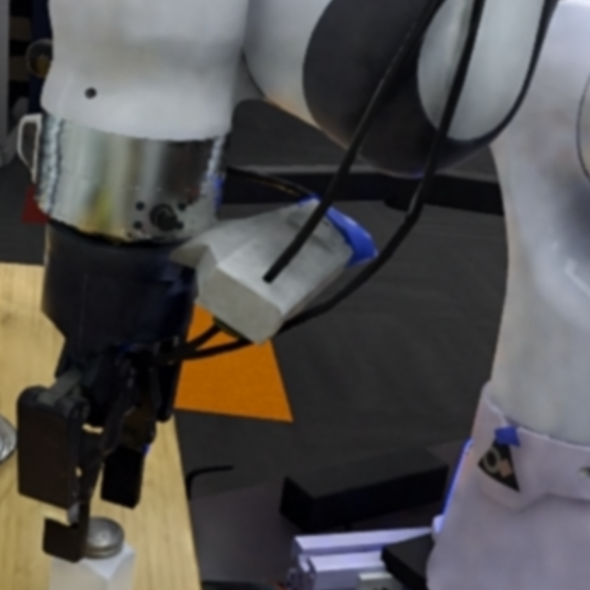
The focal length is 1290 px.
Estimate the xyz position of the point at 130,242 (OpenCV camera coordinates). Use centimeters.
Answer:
(-7.5, -2.4, 59.3)

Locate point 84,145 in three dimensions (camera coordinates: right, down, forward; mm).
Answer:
(-92, -65, 568)

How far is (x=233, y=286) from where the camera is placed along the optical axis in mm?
549

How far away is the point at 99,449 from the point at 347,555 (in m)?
0.315

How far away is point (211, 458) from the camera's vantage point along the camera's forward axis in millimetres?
2668

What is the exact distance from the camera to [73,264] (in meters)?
0.598

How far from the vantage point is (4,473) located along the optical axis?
0.862 meters

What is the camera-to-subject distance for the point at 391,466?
3.539ft

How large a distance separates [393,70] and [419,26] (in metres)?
0.019

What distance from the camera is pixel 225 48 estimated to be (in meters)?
0.572

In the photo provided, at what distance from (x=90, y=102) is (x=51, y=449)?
15.8cm

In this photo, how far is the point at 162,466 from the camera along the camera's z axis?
90.2 cm

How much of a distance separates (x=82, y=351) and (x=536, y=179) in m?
0.298

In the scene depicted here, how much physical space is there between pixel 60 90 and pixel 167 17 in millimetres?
62

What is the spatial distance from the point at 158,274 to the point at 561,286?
26.3 centimetres

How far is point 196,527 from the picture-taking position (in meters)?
1.011

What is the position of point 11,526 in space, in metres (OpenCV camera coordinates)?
(-0.178, 0.145, 0.802)

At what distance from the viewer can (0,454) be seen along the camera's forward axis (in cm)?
88.2
